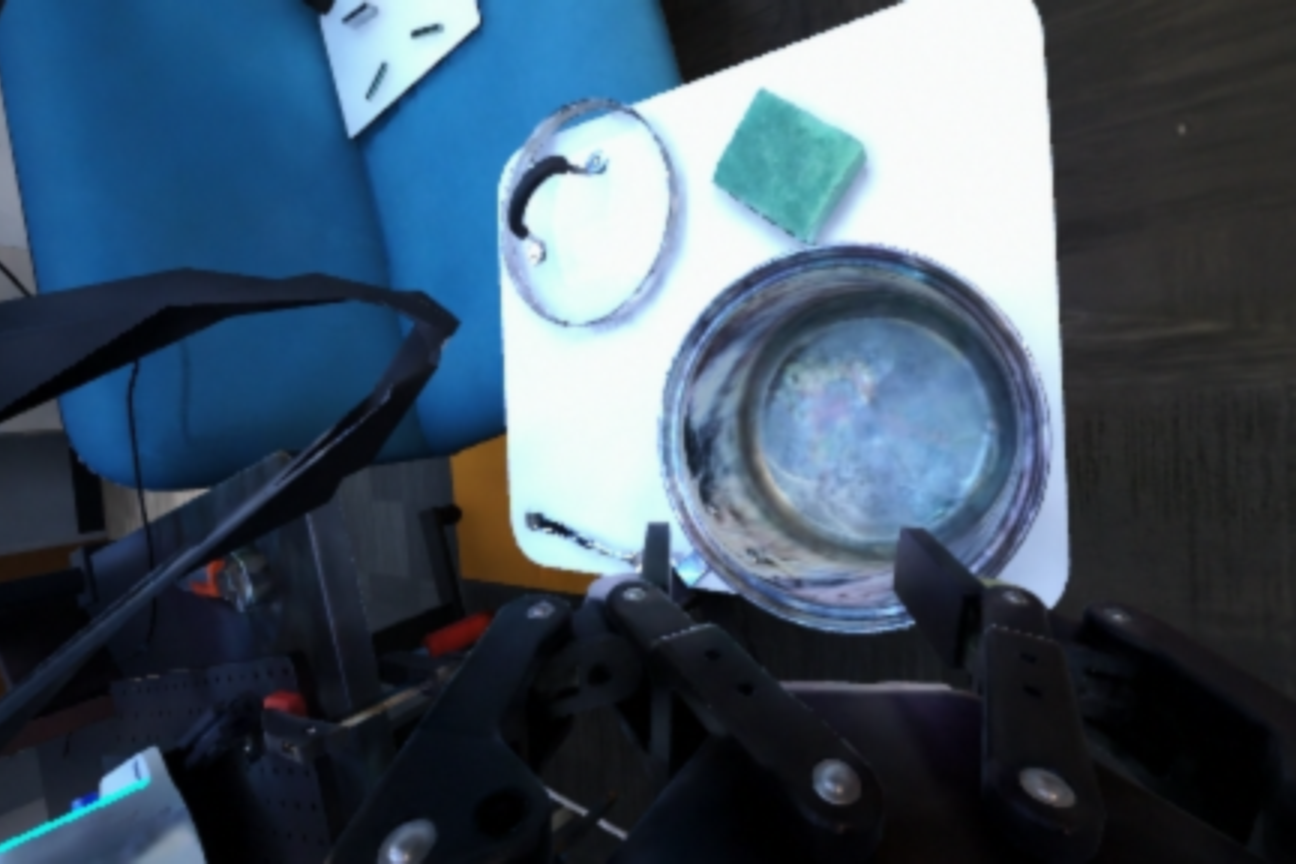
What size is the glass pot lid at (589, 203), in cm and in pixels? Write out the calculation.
Real span ≈ 16.5 cm
Edge pixels: (589, 99), (589, 327)
Span in the image = 327 - 99 = 228 px
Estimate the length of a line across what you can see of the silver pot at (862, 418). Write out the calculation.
Real span ≈ 17.8 cm
Edge pixels: (657, 438), (1049, 438)
Span in the image = 1049 - 657 = 392 px
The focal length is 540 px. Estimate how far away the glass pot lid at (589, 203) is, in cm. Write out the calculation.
Distance = focal length · real span / span in the image = 540 · 16.5 / 228 = 39.1 cm
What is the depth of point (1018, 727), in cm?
7.4
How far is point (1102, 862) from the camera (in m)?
0.063
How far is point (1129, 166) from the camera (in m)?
0.743
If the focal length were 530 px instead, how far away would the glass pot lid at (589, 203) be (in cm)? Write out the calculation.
Distance = focal length · real span / span in the image = 530 · 16.5 / 228 = 38.4 cm
